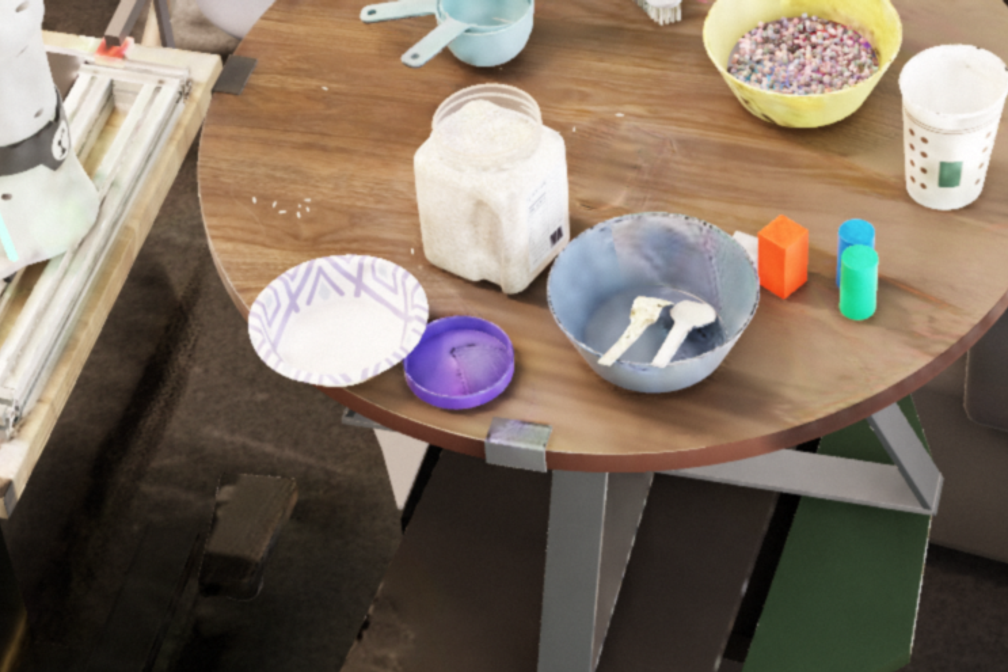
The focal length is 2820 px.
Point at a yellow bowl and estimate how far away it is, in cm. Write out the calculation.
Pixel: (802, 112)
Opposite edges: (713, 63), (891, 63)
Size in the image = 891 - 713 = 178 px
True size ≈ 15.6 cm
Depth = focal length × true size / size in the image = 2820 × 15.6 / 178 = 247.1 cm
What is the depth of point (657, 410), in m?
2.297
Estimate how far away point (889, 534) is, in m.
2.740
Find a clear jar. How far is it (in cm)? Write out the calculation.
Pixel: (518, 204)
Opposite edges: (484, 84), (498, 284)
Size in the image = √((498 - 484)² + (284 - 84)²) = 200 px
True size ≈ 16.9 cm
Depth = focal length × true size / size in the image = 2820 × 16.9 / 200 = 238.3 cm
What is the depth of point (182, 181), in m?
4.102
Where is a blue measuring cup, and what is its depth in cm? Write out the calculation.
Pixel: (506, 46)
Opposite edges: (460, 59), (533, 23)
Size in the image = √((533 - 460)² + (59 - 23)²) = 81 px
True size ≈ 7.4 cm
Depth = focal length × true size / size in the image = 2820 × 7.4 / 81 = 257.6 cm
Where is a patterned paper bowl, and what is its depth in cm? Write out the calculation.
Pixel: (322, 307)
Opposite edges: (248, 321), (427, 321)
Size in the image = 427 - 248 = 179 px
True size ≈ 14.9 cm
Depth = focal length × true size / size in the image = 2820 × 14.9 / 179 = 234.7 cm
